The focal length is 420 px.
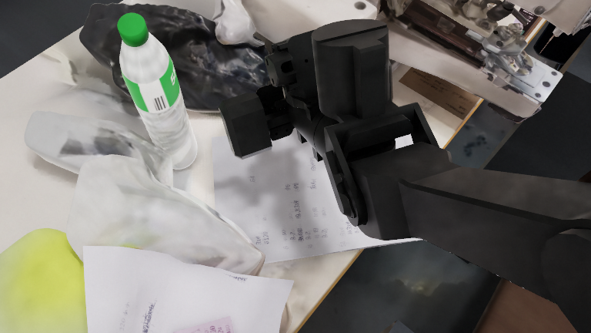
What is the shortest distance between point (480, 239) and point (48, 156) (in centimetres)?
49.0

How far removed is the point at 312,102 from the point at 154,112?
6.91 inches

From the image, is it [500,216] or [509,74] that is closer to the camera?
[500,216]

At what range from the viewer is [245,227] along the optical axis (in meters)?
0.519

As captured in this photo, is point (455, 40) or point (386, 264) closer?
point (455, 40)

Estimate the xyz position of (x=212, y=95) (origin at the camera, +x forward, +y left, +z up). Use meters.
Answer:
(0.578, 0.114, 0.097)

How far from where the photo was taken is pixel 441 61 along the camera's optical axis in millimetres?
531

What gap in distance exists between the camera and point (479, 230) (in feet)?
0.614

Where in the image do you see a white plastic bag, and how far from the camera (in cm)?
[99,213], 40.9 cm

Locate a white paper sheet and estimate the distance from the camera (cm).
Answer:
[150,283], 41.2 cm

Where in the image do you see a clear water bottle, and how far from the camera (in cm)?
(160, 89), 42.3 cm

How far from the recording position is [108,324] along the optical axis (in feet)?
1.153

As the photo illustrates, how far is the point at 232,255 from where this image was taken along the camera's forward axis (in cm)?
43.6

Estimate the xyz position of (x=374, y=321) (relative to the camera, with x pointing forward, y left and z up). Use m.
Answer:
(1.181, -0.219, -0.429)

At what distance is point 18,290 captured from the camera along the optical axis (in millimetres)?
391

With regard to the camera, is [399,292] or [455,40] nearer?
[455,40]

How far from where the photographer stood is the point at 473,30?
1.619ft

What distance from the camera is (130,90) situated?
429 mm

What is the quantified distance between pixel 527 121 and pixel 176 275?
26.29 inches

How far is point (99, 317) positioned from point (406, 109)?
298 millimetres
